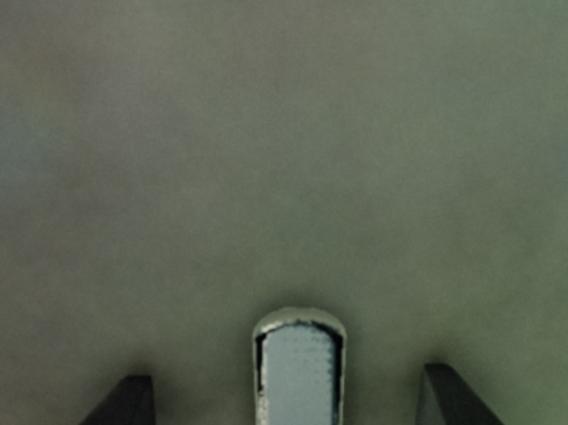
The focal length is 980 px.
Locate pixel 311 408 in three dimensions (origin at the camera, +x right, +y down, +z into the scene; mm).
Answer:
(3, 22, 108)

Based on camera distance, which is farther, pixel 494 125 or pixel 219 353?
pixel 219 353

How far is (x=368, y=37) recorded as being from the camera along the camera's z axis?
8.0 cm

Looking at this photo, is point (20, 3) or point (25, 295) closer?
point (20, 3)

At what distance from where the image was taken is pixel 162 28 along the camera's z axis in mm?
80

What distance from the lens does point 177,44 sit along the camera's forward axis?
0.08 metres

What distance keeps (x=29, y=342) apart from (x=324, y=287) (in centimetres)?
3.3

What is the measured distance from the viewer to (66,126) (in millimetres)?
87

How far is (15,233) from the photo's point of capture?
9.6 cm

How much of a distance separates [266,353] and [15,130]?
35 mm

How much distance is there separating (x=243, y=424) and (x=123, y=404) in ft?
0.07

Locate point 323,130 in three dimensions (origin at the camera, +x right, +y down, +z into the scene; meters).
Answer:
(0.003, -0.007, 0.086)

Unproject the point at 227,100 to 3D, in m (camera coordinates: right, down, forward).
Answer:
(-0.005, -0.010, 0.085)

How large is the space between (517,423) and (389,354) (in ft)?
0.07

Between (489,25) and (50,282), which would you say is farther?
(50,282)

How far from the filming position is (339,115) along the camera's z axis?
8.5 centimetres

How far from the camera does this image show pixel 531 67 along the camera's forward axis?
0.08m

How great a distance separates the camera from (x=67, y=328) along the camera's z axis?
10.5 cm

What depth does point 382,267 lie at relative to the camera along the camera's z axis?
0.10m
